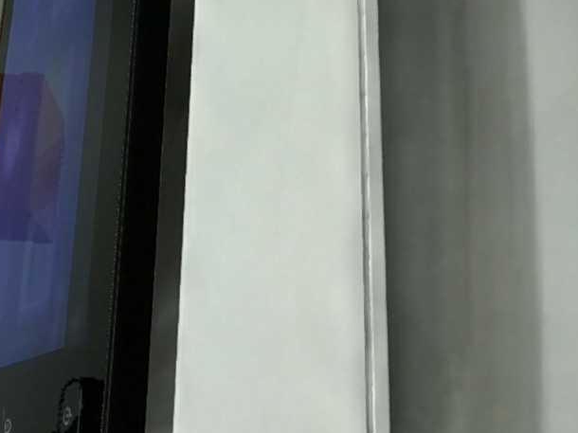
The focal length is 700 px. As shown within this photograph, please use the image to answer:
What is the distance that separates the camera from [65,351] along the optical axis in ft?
0.80

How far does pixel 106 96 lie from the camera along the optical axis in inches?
10.52

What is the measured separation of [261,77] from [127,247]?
0.12 meters

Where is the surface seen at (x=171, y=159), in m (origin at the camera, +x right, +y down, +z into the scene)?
(-0.054, -0.026, 0.329)

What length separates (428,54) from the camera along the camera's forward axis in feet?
0.51

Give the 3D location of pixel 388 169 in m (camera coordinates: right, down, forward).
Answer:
(0.020, -0.009, 0.144)

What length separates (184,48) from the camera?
1.144ft

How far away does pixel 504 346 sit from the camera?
0.423 feet

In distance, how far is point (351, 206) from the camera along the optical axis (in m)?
0.11

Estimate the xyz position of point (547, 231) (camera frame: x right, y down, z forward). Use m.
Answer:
(0.051, 0.003, 0.139)

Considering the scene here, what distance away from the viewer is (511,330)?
130 millimetres

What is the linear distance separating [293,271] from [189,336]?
0.02 metres

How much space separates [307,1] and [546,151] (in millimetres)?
59

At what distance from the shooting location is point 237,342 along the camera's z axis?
0.11m

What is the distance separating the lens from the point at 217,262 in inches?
4.43
